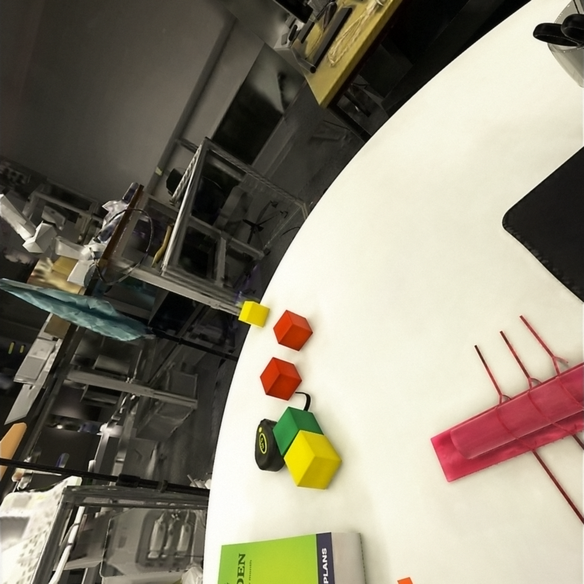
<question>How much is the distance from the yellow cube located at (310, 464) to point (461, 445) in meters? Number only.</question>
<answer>0.195</answer>
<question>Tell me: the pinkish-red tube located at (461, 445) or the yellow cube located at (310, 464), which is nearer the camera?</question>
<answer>pinkish-red tube</answer>
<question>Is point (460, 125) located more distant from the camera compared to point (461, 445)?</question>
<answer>yep</answer>
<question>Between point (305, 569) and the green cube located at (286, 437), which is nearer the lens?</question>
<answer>point (305, 569)</answer>
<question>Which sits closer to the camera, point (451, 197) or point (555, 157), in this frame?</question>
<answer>point (555, 157)</answer>
